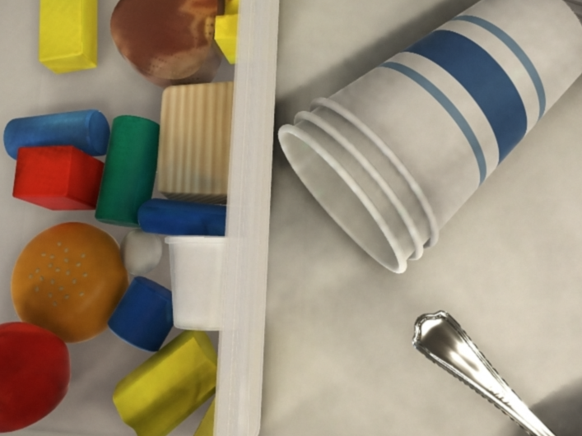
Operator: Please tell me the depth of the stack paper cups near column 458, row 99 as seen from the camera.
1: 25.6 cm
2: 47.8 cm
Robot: 1
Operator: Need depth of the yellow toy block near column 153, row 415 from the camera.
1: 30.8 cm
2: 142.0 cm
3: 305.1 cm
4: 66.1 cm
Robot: 1
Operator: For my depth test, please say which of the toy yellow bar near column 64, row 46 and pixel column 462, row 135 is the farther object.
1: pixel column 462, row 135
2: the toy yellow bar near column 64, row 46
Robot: 2
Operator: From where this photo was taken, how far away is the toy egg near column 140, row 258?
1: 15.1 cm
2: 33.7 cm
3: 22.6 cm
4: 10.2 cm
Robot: 2
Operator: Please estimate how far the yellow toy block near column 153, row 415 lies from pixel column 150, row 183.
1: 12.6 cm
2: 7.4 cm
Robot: 1
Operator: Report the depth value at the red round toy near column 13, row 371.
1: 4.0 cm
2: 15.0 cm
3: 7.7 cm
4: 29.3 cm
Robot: 4
